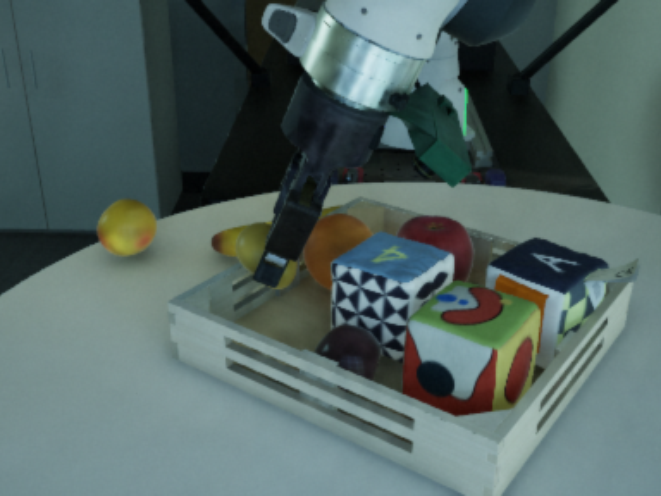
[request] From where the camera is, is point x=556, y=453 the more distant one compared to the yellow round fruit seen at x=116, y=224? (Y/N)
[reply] N
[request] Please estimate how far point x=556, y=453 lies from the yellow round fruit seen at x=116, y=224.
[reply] The real-world distance between point x=556, y=453 and the yellow round fruit seen at x=116, y=224 is approximately 484 millimetres.
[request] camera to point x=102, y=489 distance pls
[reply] Point x=102, y=489 lies at roughly 552 millimetres from the camera.
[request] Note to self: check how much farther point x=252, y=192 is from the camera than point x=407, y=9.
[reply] The offset in depth of point x=252, y=192 relative to point x=407, y=9 is 641 millimetres.
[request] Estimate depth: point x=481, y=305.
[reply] The distance between the camera and point x=481, y=305 comes out to 599 millimetres.
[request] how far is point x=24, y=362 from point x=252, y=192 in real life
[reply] Between point x=252, y=192 and point x=24, y=362, the distance is 557 millimetres.
